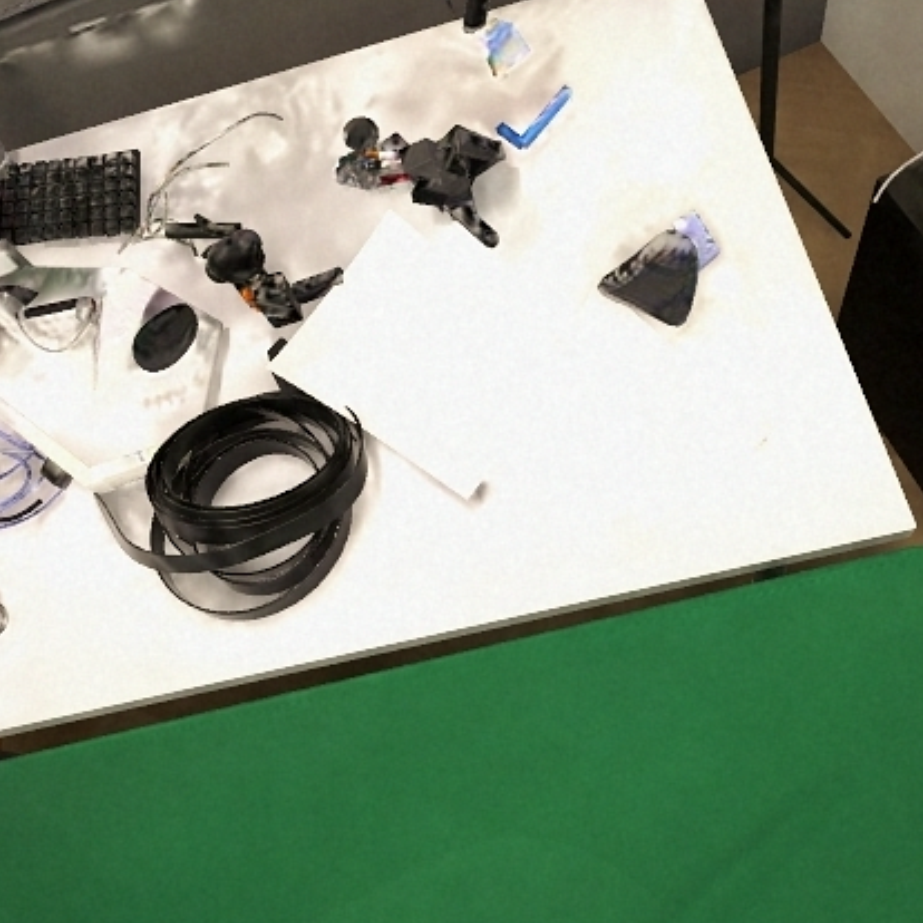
1. Between the black keyboard at (83,201) and the white paper sheet at (424,335), how far is it? Round it. Tell me briefly.
Just about 51 centimetres.
2. How wide does the white paper sheet at (424,335) measure? Round it. Tell me briefly.
I'd put it at 26 centimetres.
3. which is deeper the white paper sheet at (424,335) or the black keyboard
Tell me briefly.
the black keyboard
